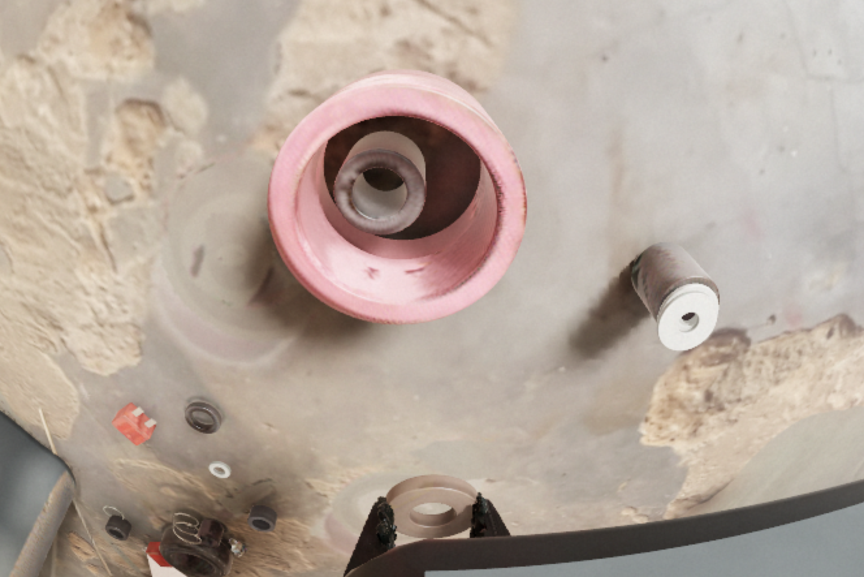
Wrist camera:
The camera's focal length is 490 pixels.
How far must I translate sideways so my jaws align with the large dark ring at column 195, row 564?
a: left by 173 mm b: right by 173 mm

a: left by 173 mm

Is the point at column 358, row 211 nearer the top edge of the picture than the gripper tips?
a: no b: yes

b: yes

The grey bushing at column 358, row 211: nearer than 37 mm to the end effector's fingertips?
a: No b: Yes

a: No

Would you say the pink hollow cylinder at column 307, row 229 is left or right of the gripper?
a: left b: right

a: left

